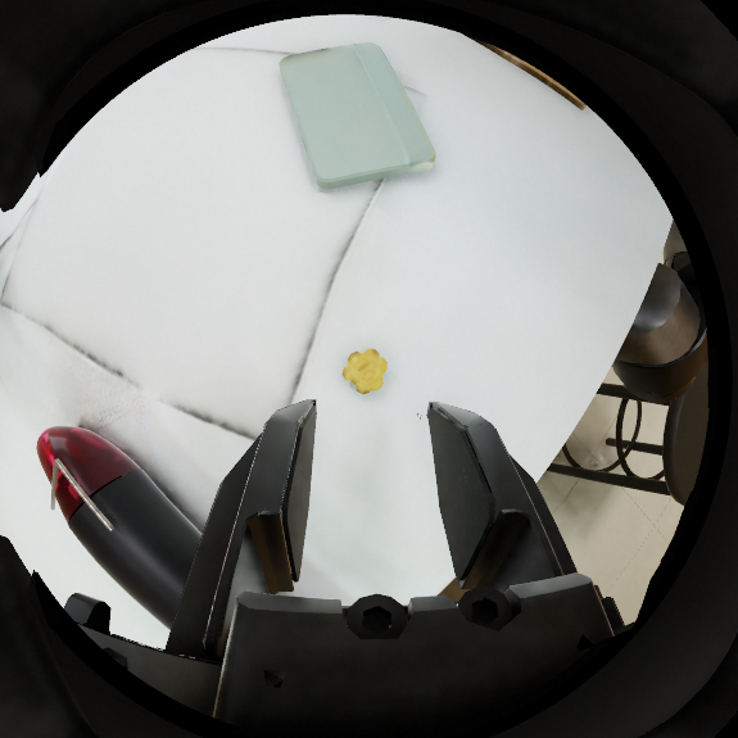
lateral gap from the gripper to the pale green slab - 0.008 metres left
approach-axis distance from the fingertips to the pale green slab - 0.074 metres
TCP line-up move for the spot at x=539, y=77 - 0.106 metres right and 0.149 metres up
